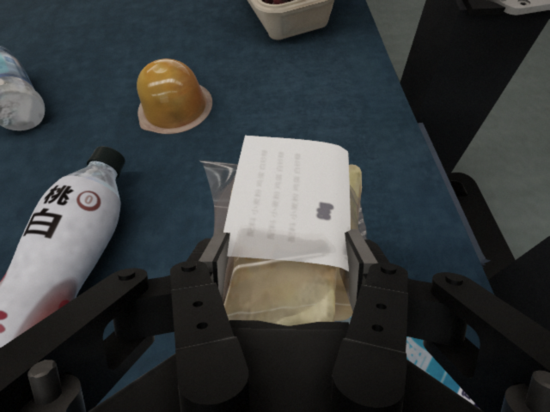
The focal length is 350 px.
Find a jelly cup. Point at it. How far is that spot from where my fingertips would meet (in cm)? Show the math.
Where the fingertips would meet: at (287, 252), depth: about 15.5 cm
Jelly cup: at (182, 103), depth: about 38.7 cm
Forward = object depth - fingertip depth = 38.7 - 15.5 = 23.2 cm
Right of the fingertips: about -10.9 cm
Down from the fingertips: about -13.6 cm
Distance = sqrt(forward^2 + right^2 + down^2) = sqrt(23.2^2 + (-10.9)^2 + (-13.6)^2) = 29.0 cm
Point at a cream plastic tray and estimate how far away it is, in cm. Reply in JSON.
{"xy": [303, 17], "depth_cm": 46.6}
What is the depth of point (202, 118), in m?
0.412
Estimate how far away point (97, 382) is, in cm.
9.1
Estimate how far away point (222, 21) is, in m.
0.522
